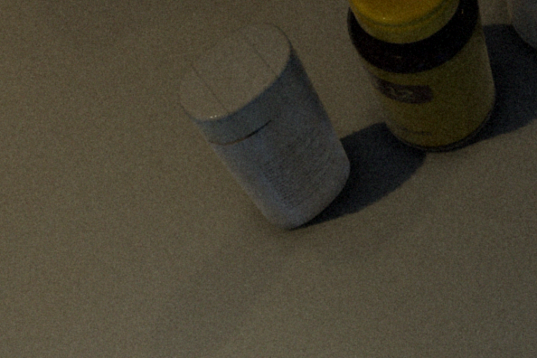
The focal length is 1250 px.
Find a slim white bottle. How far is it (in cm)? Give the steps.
Pixel: (300, 175)
Edge pixels: (241, 187), (333, 127)
Span in pixels = sqrt((333 - 241)**2 + (187 - 127)**2) = 110 px
Actual span ~ 4.5 cm
Depth = focal length * actual span / span in pixels = 1250 * 4.5 / 110 = 51.1 cm
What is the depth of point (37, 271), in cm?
58.2
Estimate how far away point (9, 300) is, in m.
0.582
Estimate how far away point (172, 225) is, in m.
0.569
